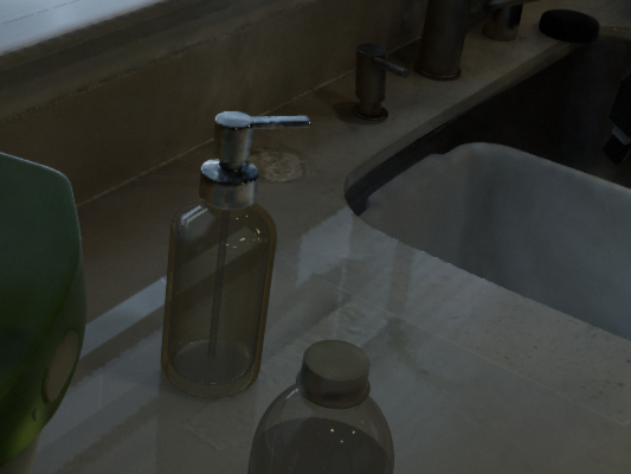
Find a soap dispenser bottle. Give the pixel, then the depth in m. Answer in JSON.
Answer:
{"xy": [226, 267], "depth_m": 0.714}

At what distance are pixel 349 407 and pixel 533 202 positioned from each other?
798mm

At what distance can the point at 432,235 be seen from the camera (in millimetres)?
1200

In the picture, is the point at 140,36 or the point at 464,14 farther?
the point at 464,14

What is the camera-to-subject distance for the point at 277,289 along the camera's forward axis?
891mm

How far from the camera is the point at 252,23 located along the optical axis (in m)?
1.079

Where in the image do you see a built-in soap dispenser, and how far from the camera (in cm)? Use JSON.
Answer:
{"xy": [366, 79], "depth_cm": 115.2}

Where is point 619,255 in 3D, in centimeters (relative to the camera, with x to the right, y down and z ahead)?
(31.8, 1.9, 121.5)

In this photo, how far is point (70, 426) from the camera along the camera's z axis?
73.1 centimetres

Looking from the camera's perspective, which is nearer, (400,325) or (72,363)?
(72,363)

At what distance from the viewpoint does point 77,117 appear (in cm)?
91.5

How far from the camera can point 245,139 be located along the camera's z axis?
697 mm

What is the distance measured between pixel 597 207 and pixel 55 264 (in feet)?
2.707

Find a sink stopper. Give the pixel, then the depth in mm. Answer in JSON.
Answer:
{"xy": [551, 20], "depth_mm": 1438}

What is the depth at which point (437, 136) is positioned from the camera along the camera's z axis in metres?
1.227

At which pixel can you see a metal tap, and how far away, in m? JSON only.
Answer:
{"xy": [438, 29], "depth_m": 1.258}

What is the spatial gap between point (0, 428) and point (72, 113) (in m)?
0.524

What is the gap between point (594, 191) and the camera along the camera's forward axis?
1.207 meters

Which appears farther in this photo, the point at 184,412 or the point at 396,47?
the point at 396,47

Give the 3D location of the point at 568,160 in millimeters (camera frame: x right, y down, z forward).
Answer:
(346, -104, 1587)

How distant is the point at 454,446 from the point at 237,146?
243mm
